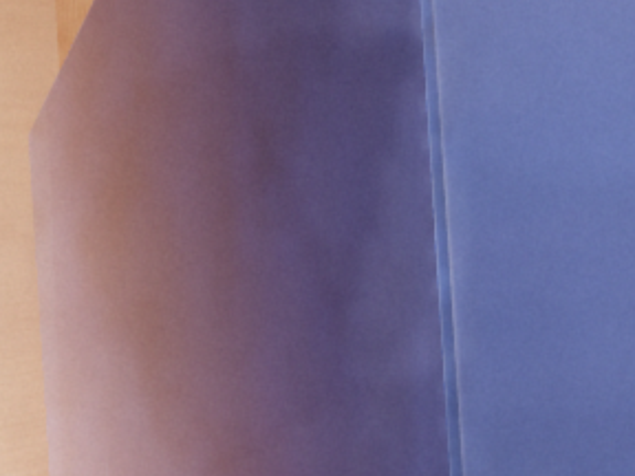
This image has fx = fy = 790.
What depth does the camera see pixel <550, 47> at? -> 6.5cm
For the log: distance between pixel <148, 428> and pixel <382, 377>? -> 9.6cm
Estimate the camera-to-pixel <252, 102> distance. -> 9.0cm
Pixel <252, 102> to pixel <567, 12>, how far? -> 3.8cm
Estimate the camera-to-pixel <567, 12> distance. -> 6.6cm
